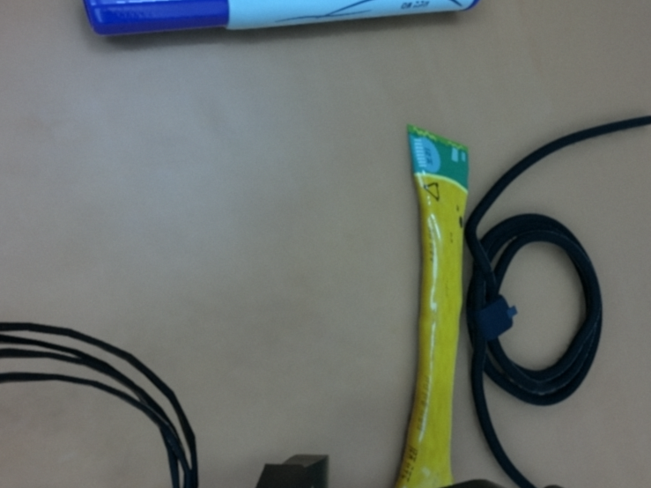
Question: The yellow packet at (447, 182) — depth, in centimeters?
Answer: 18

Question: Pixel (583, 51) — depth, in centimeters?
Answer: 22

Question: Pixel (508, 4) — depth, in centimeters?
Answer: 21

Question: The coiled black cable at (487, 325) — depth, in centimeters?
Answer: 18

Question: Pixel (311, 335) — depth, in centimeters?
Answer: 17

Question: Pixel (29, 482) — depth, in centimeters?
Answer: 13

